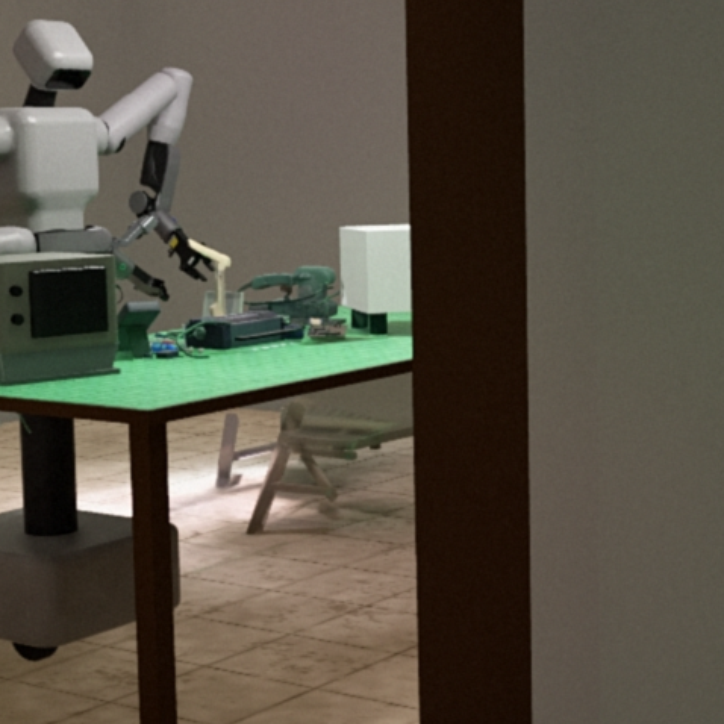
Which of the surface at [99, 288] and the surface at [35, 221] is at the front, depth-wise?
surface at [99, 288]

What distance separates the dark green power sander at [321, 279] from the radio at [268, 326]? In m, please. Digits only.
0.40

Depth of the dark grey multimeter at [137, 335] from the viewer? In m, please. Digits only.
3.92

Let me check the distance from the surface at [2, 633] to the dark grey multimeter at [137, 335]. In m, please. Digits only.
0.79

Depth estimate for the dark green power sander at [321, 279], please. In m, please. Digits only.
4.51

